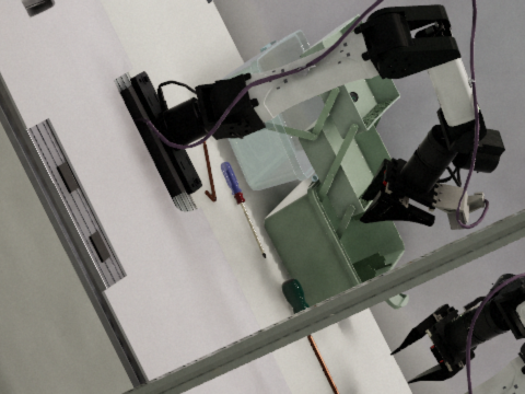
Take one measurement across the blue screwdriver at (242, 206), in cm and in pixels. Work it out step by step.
True size ~ 17.3 cm
Edges: (223, 162), (264, 258)
Size in pixels = sqrt((264 - 223)**2 + (258 - 162)**2) = 104 px
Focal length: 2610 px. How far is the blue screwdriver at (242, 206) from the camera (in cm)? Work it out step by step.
Depth = focal length * true size / size in pixels = 2610 * 17.3 / 104 = 434.2 cm
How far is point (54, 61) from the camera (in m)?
3.735
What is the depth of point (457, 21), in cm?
470.9
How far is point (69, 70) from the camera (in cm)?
378.2
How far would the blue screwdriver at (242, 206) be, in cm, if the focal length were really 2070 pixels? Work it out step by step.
Depth = focal length * true size / size in pixels = 2070 * 17.3 / 104 = 344.3 cm
